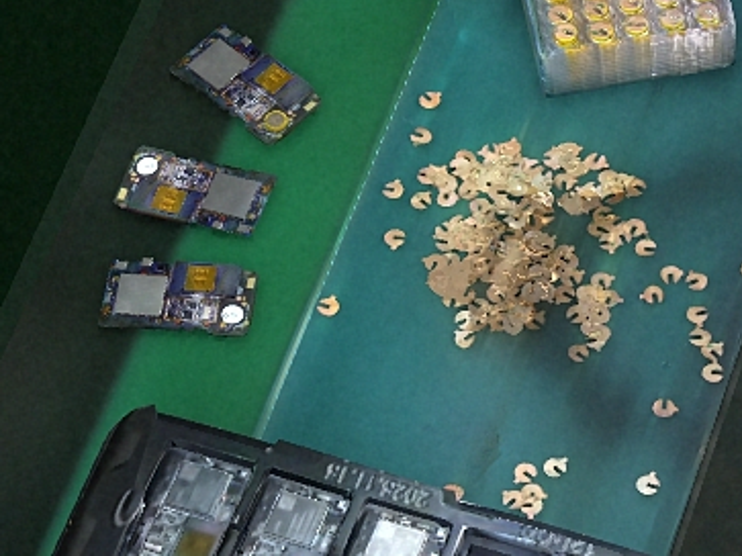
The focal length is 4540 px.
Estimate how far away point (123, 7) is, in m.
2.338
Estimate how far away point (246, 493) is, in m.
3.568
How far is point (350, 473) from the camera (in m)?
3.579
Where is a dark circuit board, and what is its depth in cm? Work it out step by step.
Location: (131, 283)
Edges: (106, 290), (255, 302)
Apparent size = sqrt((255 - 106)^2 + (302 - 290)^2) = 149 px
Actual size ≈ 12.9 cm
Distance = focal length * actual size / apparent size = 4540 * 12.9 / 149 = 393.1 cm
